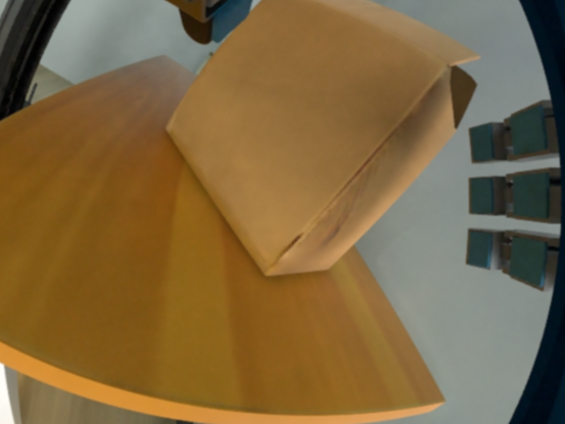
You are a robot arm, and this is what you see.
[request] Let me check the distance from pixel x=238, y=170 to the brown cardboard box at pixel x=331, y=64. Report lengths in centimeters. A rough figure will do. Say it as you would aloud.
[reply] Twelve centimetres.
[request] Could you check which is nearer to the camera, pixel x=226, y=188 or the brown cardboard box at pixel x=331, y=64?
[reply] The brown cardboard box at pixel x=331, y=64.
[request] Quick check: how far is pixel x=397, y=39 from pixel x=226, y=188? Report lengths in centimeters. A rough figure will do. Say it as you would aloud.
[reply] Twenty centimetres.
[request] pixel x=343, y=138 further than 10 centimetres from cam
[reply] Yes.
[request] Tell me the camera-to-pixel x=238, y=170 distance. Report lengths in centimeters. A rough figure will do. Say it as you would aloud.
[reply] Twenty-six centimetres.
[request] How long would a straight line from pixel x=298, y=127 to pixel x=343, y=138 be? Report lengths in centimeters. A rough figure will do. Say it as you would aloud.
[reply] Four centimetres.
